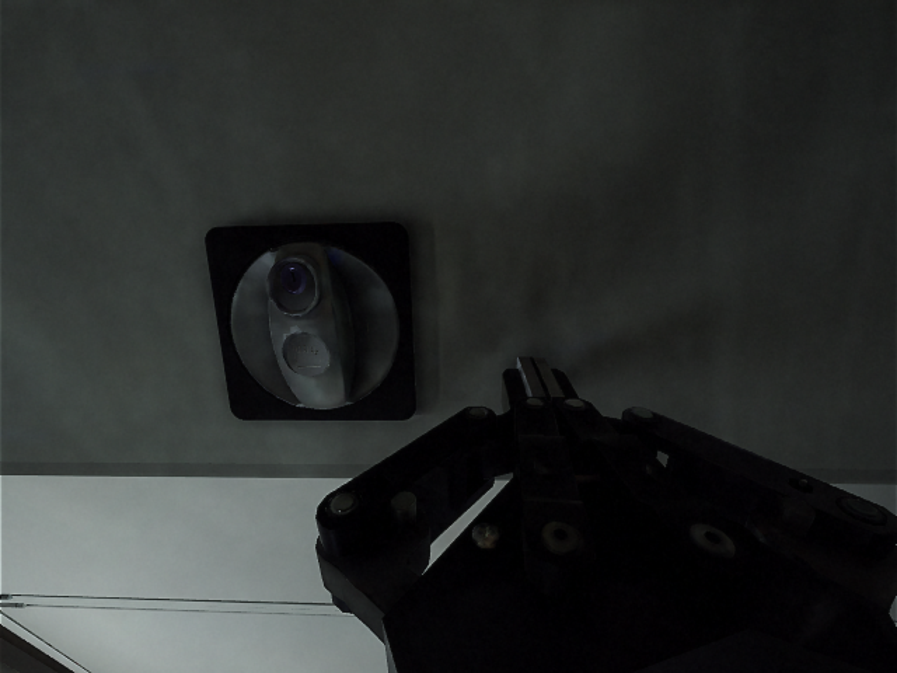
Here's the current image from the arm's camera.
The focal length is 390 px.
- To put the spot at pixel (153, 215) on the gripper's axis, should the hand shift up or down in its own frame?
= up
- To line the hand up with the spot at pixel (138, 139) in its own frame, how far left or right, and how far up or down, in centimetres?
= 16.3 to the left, then 9.5 up
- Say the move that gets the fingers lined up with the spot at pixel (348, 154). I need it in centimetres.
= 7.6 to the left, then 8.9 up
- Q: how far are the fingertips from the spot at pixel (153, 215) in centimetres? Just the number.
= 17.5
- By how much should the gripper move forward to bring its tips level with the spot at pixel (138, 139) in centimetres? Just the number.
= 2.3
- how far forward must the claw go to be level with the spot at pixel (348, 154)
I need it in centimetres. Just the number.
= 1.9
